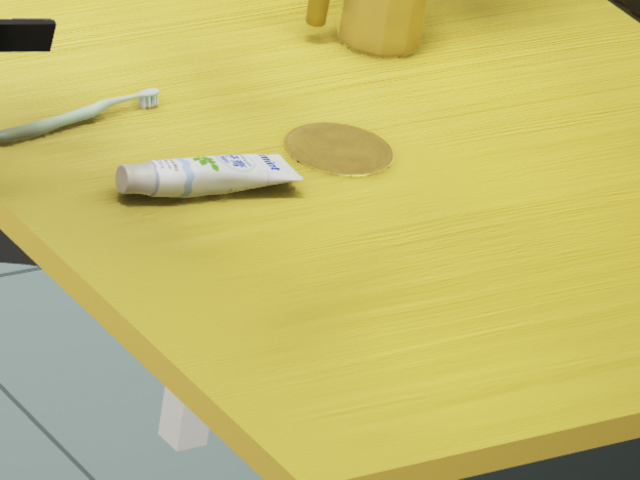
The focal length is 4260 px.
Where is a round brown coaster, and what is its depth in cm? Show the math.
Pixel: (321, 140)
Edge pixels: (284, 140), (393, 158)
Apparent size = sqrt((393 - 284)**2 + (158 - 140)**2) = 110 px
Actual size ~ 10.0 cm
Distance from the camera = focal length * actual size / apparent size = 4260 * 10.0 / 110 = 387.3 cm
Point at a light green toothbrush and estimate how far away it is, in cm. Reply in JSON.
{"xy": [34, 127], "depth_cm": 378.8}
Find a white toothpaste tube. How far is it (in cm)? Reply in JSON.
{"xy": [224, 181], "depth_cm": 371.9}
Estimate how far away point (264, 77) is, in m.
3.957
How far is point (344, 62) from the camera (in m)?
4.006
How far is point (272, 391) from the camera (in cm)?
344.3
